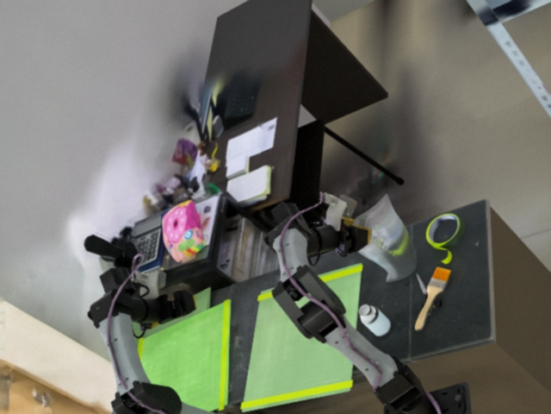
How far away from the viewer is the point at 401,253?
229.5cm

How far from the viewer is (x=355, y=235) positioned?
2187 mm

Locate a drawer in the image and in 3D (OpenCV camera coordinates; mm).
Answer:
[246,260], at (-89, 164, 2960)

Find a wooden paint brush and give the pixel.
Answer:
(435, 282)

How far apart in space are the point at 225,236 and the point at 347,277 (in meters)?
0.633

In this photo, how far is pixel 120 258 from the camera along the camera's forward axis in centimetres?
293.4

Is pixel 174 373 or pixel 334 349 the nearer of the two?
pixel 334 349

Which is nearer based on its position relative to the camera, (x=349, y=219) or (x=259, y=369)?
(x=349, y=219)

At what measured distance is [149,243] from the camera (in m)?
2.955

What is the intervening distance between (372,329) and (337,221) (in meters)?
0.299

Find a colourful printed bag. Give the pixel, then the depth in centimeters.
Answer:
(175, 224), 287.3 centimeters

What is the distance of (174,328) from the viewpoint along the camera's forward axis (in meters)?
2.813

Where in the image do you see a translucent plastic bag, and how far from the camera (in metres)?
(393, 240), 2.269 metres

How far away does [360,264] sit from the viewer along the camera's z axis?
8.125ft

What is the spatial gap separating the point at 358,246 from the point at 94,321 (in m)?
0.620

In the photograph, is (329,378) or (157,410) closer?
(157,410)

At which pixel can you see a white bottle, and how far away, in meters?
(376,321), 2.259 meters

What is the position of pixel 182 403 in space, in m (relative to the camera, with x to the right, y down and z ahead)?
(-0.207, 0.434, 2.119)

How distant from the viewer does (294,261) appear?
1.948 m

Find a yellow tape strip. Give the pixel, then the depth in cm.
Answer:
(293,396), 237.4 cm

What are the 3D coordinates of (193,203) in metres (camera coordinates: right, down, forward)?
(-0.253, -0.009, 2.938)

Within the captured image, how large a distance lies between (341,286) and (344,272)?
1.57 inches

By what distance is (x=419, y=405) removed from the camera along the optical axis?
2035mm
